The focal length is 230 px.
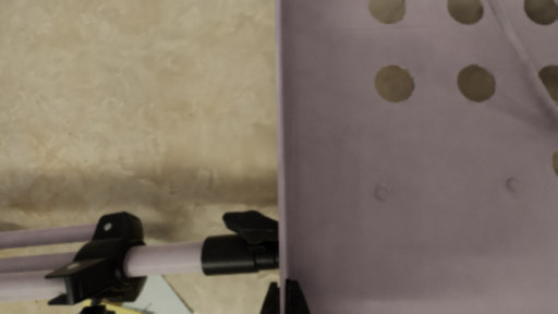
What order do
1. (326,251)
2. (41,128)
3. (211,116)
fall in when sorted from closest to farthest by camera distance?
(326,251) → (211,116) → (41,128)

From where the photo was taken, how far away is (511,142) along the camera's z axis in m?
0.116

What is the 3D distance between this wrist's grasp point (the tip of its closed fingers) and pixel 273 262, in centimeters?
4.8

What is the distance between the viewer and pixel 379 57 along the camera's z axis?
0.120 metres

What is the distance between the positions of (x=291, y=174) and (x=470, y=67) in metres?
0.176

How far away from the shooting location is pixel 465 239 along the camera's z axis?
0.357 ft

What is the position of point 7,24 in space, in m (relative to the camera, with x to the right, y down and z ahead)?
(-0.303, -0.147, 0.259)

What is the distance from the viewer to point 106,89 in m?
0.232

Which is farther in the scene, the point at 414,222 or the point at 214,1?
the point at 214,1

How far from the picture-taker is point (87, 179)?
0.748 ft

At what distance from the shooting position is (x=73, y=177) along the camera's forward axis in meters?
0.231

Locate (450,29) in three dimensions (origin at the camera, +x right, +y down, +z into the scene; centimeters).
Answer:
(9.1, -6.7, 12.4)

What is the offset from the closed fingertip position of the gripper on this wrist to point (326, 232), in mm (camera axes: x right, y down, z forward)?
(19, -20, 15)

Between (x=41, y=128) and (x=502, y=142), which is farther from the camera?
(x=41, y=128)

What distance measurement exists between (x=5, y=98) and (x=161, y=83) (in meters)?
0.186

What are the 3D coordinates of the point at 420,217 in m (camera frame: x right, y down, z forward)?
(0.066, 0.028, 0.109)

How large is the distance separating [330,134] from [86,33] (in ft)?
0.928

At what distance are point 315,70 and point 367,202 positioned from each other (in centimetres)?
6.9

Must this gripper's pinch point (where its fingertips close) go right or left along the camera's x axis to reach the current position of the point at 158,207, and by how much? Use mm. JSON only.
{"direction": "left", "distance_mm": 113}

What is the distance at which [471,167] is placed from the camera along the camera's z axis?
0.373ft

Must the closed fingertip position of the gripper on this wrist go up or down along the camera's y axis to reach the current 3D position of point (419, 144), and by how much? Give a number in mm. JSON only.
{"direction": "up", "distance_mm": 61}

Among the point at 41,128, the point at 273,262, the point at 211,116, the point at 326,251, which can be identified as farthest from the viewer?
the point at 41,128

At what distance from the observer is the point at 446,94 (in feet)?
0.388

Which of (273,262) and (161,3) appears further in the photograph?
(161,3)

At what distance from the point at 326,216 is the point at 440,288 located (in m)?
0.060

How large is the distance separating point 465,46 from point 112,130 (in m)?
0.283

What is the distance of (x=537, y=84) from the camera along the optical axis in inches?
3.96
